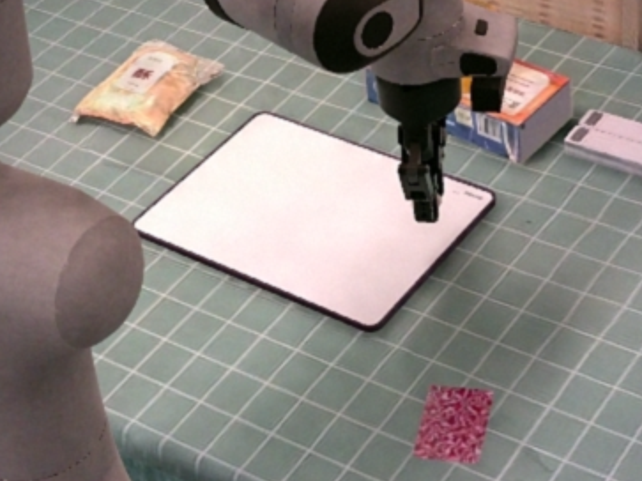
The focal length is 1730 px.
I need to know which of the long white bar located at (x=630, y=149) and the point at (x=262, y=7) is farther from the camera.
long white bar located at (x=630, y=149)

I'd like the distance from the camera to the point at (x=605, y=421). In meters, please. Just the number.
1.47

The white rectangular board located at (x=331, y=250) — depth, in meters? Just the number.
1.67

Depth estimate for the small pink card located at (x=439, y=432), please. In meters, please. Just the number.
1.48

